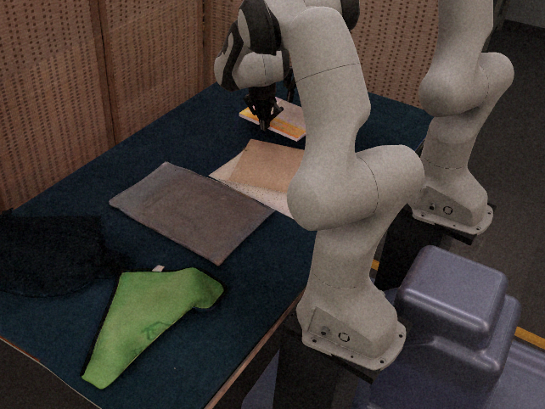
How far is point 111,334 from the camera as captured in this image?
114.1cm

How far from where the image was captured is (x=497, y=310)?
4.199ft

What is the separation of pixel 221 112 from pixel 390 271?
0.700 meters

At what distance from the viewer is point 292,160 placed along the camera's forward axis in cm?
166.1

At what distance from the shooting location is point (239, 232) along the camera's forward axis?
139.9cm

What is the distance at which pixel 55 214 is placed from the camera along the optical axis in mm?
1425

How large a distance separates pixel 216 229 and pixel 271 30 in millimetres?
543

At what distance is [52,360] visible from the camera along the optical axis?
1102 millimetres

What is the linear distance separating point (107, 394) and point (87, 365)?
0.074m

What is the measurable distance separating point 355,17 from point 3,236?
2.899 feet

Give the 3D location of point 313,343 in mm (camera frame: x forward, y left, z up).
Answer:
(1157, -80, -269)

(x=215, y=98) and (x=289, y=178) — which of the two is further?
(x=215, y=98)

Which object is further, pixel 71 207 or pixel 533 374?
pixel 533 374

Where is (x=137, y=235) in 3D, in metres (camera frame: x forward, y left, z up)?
(1.388, 0.316, -0.072)

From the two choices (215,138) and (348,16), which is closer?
(348,16)

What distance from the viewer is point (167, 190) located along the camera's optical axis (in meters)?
1.496

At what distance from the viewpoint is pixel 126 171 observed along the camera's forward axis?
1.579m

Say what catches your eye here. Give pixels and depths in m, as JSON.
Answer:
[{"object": "grey pouch", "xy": [218, 232], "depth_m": 1.391}, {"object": "green cloth", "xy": [151, 303], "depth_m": 1.215}, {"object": "dark cloth bag", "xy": [30, 244], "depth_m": 1.304}]
